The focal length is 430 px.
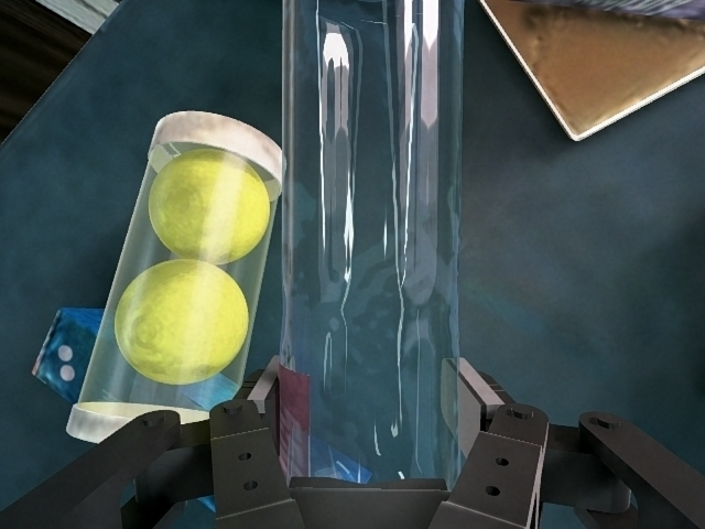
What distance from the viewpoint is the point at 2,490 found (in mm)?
340

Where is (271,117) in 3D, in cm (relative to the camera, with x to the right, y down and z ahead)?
(-5.2, -9.4, 27.3)

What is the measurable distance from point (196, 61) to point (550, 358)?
0.288 metres

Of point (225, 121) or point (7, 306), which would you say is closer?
point (225, 121)

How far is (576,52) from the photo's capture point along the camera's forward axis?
218mm

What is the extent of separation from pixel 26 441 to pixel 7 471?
3.3cm

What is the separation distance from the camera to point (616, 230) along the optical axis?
8.77 inches

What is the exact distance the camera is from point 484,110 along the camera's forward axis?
239mm

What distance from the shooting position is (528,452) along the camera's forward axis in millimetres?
83

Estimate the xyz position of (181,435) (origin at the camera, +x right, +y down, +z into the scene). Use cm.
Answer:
(-4.3, 4.3, 10.9)

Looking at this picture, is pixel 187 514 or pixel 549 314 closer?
pixel 549 314

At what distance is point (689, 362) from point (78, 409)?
28.5 cm

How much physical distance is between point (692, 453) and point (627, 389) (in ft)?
0.137

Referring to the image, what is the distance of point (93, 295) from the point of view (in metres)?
0.313

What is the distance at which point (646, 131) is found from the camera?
0.218m

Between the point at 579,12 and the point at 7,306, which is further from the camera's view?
the point at 7,306

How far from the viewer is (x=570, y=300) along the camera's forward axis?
0.229m
